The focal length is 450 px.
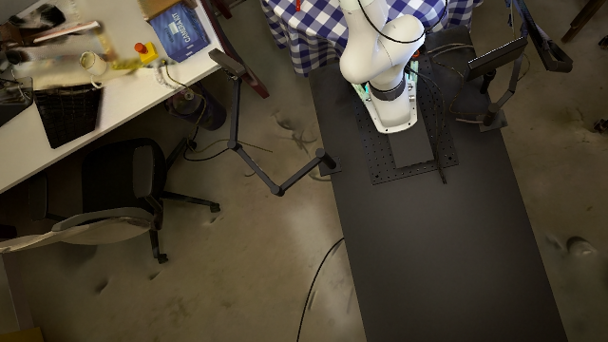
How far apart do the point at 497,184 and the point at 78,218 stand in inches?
56.66

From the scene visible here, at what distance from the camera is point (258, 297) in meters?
2.398

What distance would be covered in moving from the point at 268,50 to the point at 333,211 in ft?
3.353

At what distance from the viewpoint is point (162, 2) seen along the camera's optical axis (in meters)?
1.885

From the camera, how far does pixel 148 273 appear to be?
258.2 cm

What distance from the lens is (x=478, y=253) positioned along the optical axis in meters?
1.477

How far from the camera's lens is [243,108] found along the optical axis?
8.604 ft

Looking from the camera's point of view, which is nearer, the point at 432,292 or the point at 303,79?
the point at 432,292

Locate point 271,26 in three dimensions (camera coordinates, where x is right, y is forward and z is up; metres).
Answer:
(-0.154, 2.129, 0.681)

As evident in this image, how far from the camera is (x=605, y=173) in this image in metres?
2.100

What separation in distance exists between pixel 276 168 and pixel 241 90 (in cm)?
52.3

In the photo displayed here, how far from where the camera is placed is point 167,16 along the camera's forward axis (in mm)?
1879

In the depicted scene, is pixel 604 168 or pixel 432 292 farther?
pixel 604 168

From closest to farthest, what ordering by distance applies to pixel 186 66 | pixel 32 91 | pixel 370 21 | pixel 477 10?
pixel 370 21
pixel 186 66
pixel 32 91
pixel 477 10

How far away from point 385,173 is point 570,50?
4.462 feet

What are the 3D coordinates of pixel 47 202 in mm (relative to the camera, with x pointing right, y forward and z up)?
(-1174, 2070, -145)

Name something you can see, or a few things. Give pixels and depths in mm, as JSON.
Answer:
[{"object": "emergency stop button", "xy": [148, 55], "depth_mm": 1907}, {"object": "blue carton", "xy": [180, 37], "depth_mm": 1845}, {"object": "desk chair", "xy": [125, 181], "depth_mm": 2207}]

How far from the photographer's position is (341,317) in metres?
2.275
